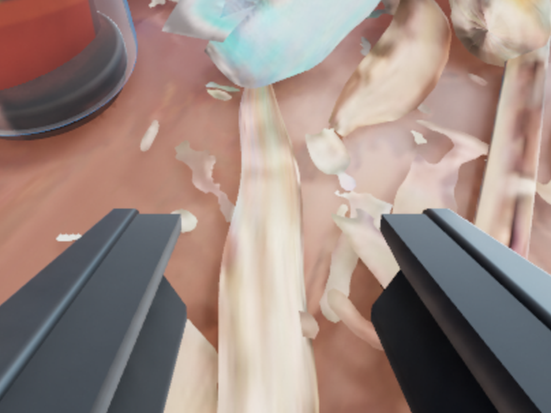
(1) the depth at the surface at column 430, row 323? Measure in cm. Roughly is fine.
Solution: 7 cm.
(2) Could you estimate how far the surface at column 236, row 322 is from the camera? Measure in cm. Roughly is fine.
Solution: 9 cm.
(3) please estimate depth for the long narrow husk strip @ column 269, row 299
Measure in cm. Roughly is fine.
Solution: 9 cm.
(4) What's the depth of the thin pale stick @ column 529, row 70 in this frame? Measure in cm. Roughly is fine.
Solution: 13 cm.
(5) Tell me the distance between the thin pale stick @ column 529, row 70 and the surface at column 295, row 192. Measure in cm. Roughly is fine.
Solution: 8 cm.
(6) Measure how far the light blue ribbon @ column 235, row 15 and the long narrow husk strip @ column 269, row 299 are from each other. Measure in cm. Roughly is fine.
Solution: 7 cm.
